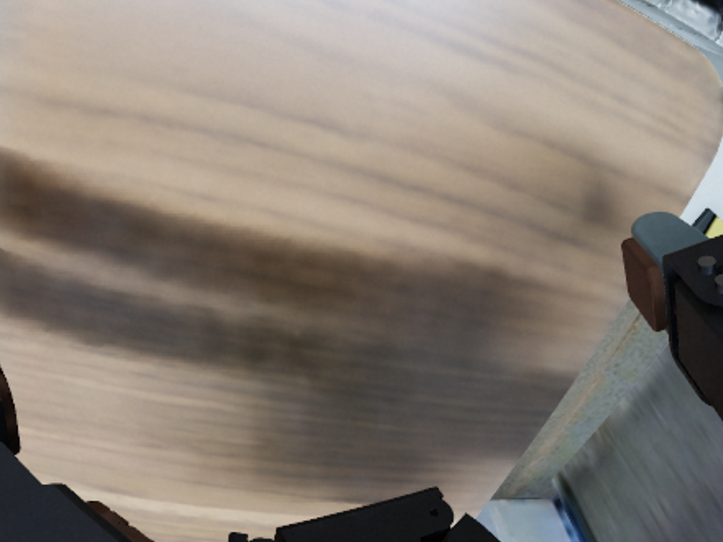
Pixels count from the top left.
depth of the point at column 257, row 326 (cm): 17
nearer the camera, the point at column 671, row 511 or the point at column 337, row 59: point at column 337, row 59
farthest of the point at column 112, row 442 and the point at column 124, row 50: point at column 112, row 442
